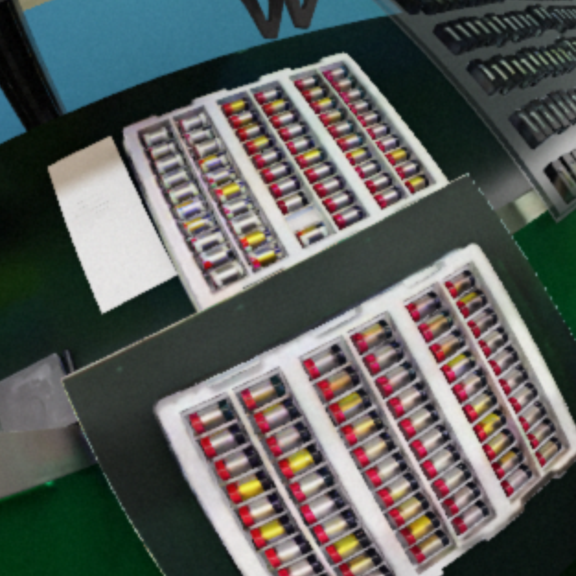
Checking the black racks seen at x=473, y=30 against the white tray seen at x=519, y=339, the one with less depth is the white tray.
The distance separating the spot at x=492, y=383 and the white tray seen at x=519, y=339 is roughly 2.1 inches.
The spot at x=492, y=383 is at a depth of 14.5 inches.
